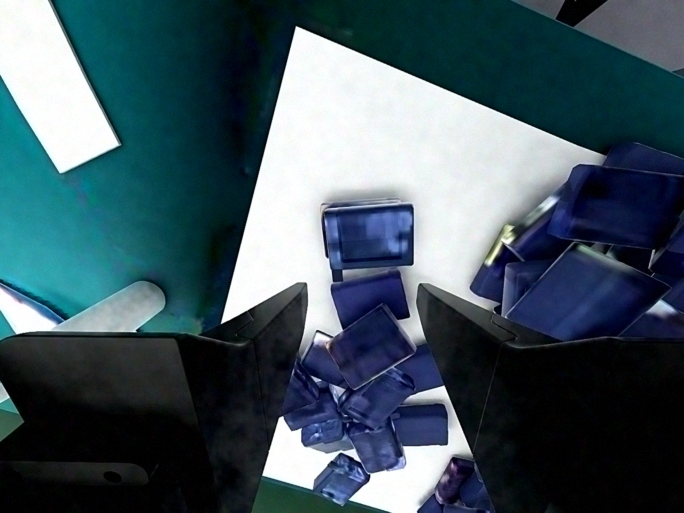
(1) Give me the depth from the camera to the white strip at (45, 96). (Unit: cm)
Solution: 15.0
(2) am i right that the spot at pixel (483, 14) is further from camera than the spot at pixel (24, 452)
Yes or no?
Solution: Yes
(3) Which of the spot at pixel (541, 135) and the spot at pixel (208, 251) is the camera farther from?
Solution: spot at pixel (208, 251)
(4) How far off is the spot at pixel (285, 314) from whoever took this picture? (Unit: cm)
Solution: 7.9
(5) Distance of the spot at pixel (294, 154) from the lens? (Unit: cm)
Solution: 15.4
